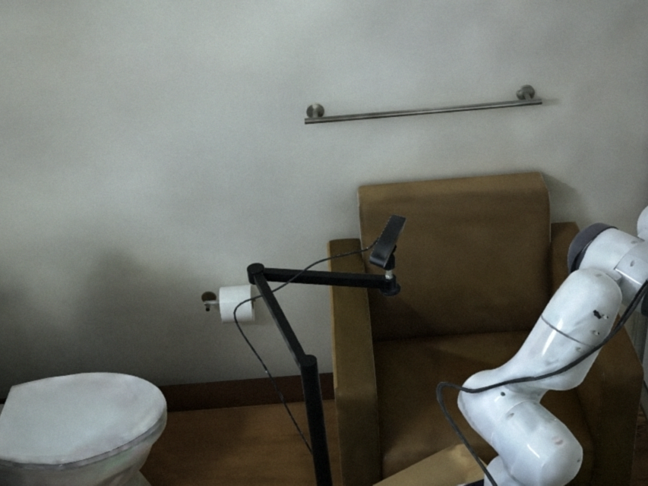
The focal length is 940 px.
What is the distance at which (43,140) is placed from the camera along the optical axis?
276.6 cm

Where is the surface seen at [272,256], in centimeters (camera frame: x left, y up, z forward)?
(16.7, -4.3, 302.5)

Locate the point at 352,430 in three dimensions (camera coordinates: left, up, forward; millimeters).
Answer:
(-72, -485, 2422)

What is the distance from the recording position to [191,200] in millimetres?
2899

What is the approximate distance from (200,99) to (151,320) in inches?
33.05

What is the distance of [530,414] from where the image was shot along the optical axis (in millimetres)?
1563

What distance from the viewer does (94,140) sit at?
109.10 inches

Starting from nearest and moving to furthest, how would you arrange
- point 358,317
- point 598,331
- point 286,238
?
point 598,331 < point 358,317 < point 286,238

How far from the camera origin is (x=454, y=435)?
253.0 cm

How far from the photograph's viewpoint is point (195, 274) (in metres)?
3.05

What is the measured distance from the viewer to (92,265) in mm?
3018

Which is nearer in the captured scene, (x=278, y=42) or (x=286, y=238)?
(x=278, y=42)

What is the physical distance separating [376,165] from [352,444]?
0.87 m

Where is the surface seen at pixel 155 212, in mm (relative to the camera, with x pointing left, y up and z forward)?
(526, 96, 2917)

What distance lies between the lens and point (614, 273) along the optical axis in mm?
1552

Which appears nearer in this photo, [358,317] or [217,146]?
[358,317]

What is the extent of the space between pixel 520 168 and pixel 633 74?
41.9cm

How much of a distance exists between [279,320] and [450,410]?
2.834 feet

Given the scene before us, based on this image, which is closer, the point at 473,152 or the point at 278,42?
the point at 278,42

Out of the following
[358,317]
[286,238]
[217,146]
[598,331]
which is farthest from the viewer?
[286,238]

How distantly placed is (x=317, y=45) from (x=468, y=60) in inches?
17.05

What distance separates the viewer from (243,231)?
2968mm

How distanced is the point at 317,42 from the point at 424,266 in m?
0.73
